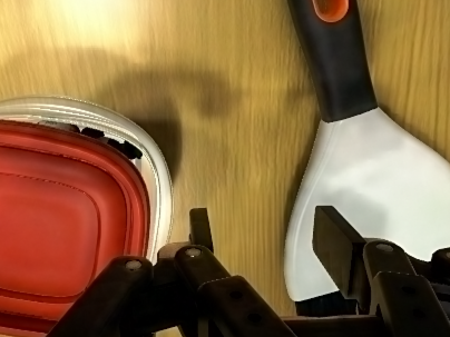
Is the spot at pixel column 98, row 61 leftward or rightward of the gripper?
left

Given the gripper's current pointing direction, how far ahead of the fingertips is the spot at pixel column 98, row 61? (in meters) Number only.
0.103

